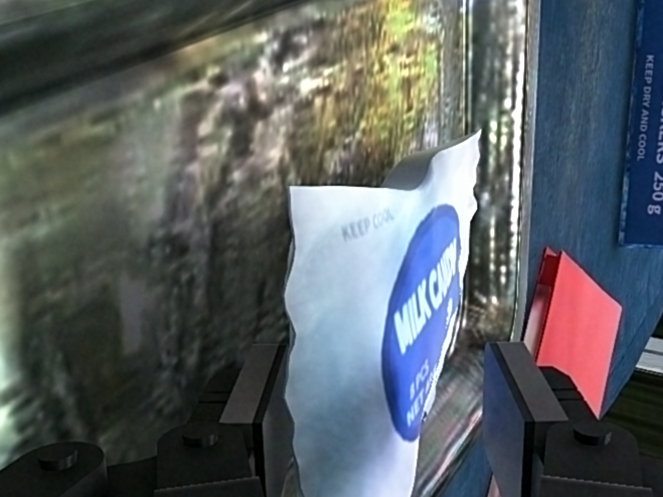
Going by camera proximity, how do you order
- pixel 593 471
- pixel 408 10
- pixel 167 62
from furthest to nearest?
pixel 408 10
pixel 167 62
pixel 593 471

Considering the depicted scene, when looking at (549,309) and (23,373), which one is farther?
(549,309)

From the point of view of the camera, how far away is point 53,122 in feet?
0.422

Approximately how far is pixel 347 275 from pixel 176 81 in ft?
0.158

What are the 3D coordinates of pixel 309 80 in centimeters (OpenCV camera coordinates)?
(-0.5, -3.9, 19.1)

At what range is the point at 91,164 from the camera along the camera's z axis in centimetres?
13.6

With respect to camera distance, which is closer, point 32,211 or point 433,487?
point 32,211

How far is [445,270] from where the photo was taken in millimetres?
193

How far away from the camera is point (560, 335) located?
428 mm

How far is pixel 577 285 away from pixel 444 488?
0.205 metres

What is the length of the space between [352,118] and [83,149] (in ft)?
0.299

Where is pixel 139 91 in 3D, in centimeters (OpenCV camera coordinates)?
(-3.3, -2.7, 14.4)

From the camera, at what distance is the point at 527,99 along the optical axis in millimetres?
279

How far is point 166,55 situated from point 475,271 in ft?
0.594

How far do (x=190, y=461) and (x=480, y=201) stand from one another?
0.664 ft

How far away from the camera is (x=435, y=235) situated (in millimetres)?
181

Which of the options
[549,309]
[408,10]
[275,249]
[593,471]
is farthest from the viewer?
[549,309]

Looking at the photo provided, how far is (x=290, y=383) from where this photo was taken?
12.8 centimetres

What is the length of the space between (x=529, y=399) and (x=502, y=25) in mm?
171

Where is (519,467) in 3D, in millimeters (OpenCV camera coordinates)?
(29, 33, 123)

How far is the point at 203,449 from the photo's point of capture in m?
0.111

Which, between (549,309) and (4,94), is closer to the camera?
(4,94)

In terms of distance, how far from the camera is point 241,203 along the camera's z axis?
0.175 m
